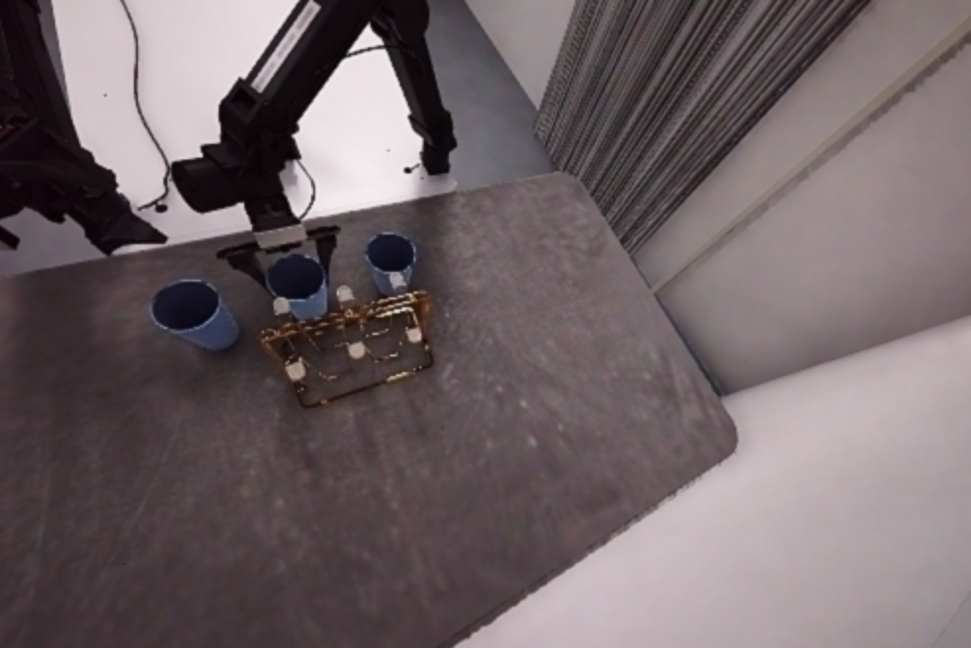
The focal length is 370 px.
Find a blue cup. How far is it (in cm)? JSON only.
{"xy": [215, 331], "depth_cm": 56.3}
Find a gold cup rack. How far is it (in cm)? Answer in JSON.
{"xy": [282, 306], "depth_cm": 52.8}
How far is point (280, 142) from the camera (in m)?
0.478
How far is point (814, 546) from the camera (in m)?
0.368
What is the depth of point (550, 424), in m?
0.702
